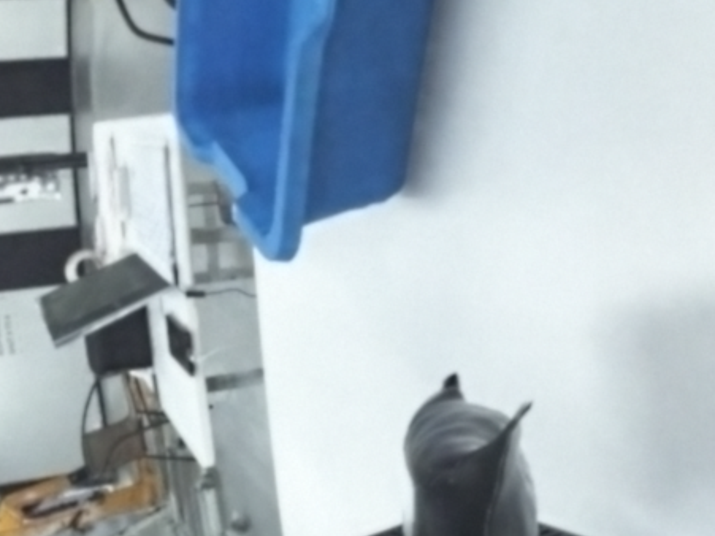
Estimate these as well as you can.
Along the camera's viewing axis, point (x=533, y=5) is 29.3 cm out.
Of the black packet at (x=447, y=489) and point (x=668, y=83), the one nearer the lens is the black packet at (x=447, y=489).
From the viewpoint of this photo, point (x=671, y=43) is 23.2 cm away.
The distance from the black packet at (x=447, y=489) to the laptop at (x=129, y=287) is 122.5 cm.
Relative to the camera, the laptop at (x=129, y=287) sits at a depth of 131.5 cm.
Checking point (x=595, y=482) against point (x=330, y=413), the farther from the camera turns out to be point (x=330, y=413).
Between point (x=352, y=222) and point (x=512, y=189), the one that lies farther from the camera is point (x=352, y=222).
